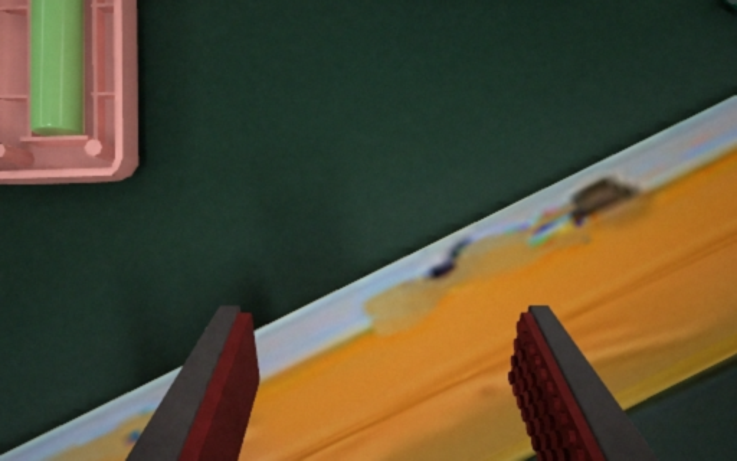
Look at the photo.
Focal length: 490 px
Query: what is distance of the surface at (74, 91) to the camera
Report lengths in centimeters. Answer in a sentence.
Result: I'd say 14.6 cm.
Query: Check which of the surface at (256, 160) and the surface at (576, 415) is farther from the camera. Tell me briefly.
Result: The surface at (256, 160), by depth.
Query: What's the camera depth reading for the surface at (117, 247), in centimeters? Answer in a sentence.
Result: It's 15.6 cm away.
Query: Between the surface at (576, 415) and the surface at (74, 91), how far is it, in centimeters? Tell me briefly.
Result: Looks like 15.7 cm.
